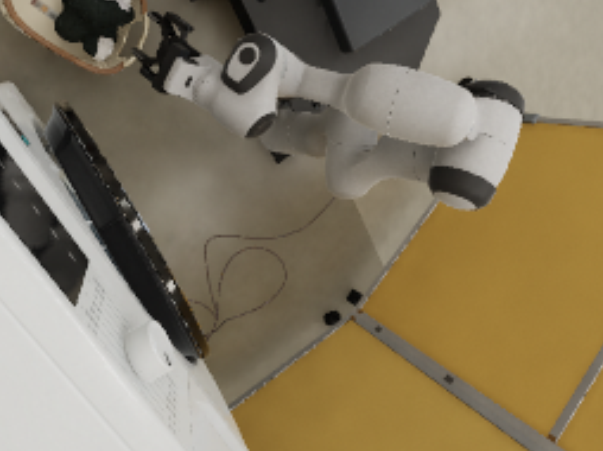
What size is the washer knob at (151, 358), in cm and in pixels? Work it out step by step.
True span ≈ 5.2 cm
Edge pixels: (136, 327), (160, 377)
Span in pixels = √((160 - 136)² + (377 - 327)²) = 55 px
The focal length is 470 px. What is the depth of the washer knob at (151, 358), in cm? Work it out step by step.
Depth = focal length × true span / span in pixels = 470 × 5.2 / 55 = 44.4 cm
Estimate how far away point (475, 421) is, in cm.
105.5
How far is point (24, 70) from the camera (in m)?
1.064
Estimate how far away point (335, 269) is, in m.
1.548
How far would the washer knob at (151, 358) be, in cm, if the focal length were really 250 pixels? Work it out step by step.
Depth = focal length × true span / span in pixels = 250 × 5.2 / 55 = 23.6 cm
